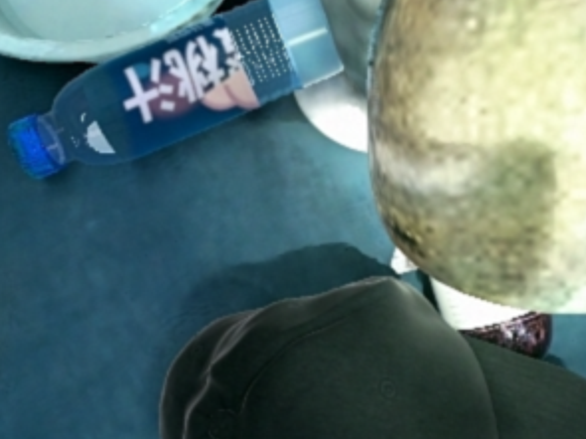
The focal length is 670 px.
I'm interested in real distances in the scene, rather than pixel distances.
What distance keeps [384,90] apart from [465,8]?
0.025 m

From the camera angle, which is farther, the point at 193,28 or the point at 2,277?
the point at 2,277

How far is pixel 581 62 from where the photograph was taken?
11.3cm

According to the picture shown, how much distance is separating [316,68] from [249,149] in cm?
8.3

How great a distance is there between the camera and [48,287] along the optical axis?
47.0 centimetres

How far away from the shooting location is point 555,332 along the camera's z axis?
1.482 feet

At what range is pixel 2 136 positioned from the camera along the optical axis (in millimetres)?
492

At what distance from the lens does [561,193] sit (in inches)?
4.93

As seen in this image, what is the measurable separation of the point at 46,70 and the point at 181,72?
0.451ft

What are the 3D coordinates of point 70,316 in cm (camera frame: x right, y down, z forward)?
(-15.3, 6.7, 46.5)

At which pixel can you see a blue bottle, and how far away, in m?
(211,92), 0.427 m

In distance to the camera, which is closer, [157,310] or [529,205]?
[529,205]

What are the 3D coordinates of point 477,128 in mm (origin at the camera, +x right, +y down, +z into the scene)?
(34, -17, 123)

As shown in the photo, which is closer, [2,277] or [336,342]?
[336,342]

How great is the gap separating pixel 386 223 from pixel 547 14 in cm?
5.7

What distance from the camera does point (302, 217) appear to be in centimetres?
47.3

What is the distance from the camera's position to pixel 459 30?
11.6 centimetres

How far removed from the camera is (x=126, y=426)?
45.0 cm
